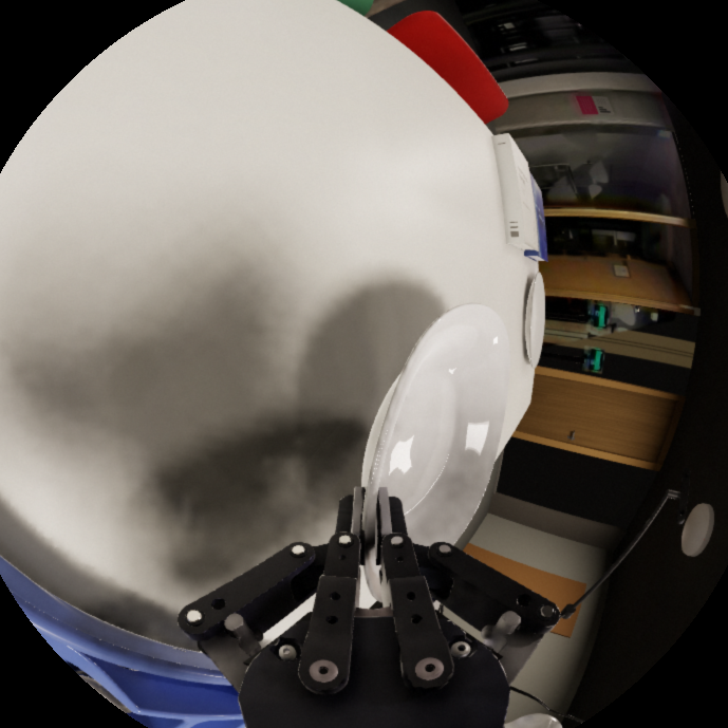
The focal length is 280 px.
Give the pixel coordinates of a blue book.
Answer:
(542, 245)

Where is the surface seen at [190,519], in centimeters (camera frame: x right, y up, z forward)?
(-10.1, -9.0, 12.7)

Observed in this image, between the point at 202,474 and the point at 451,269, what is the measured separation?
0.311 m

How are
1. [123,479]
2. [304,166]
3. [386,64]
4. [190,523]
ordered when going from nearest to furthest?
[123,479] < [190,523] < [304,166] < [386,64]

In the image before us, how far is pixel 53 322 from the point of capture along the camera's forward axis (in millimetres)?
69

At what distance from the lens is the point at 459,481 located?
251 millimetres

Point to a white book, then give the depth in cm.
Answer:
(515,227), 44.9 cm

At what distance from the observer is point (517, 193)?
42.3cm

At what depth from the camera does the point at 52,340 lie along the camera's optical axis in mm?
70

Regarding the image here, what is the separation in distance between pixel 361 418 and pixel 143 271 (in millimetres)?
184

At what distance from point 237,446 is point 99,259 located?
0.124m

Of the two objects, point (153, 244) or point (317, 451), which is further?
point (317, 451)

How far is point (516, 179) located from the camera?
0.413 metres

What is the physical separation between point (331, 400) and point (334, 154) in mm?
180

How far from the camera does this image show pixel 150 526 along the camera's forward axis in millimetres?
108

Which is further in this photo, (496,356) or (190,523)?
(496,356)

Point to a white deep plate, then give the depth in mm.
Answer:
[431, 476], 230 mm

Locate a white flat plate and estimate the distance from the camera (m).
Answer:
(535, 330), 0.761 m

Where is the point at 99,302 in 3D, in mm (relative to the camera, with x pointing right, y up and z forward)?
(-117, 29, 86)

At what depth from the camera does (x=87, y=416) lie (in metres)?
0.085

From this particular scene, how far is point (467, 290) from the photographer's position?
347mm
